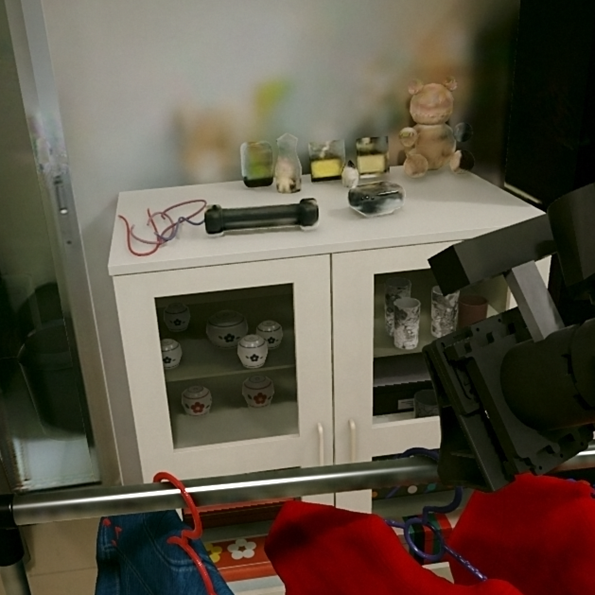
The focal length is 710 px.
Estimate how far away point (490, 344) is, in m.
0.443
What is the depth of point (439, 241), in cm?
130.0
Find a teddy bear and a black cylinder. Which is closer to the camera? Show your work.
Teddy bear: at (432, 107), depth ~ 159.2 cm
Black cylinder: at (284, 217), depth ~ 131.4 cm
Compare the depths: 131.4 < 159.2
Closer: black cylinder
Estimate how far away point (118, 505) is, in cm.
59.7
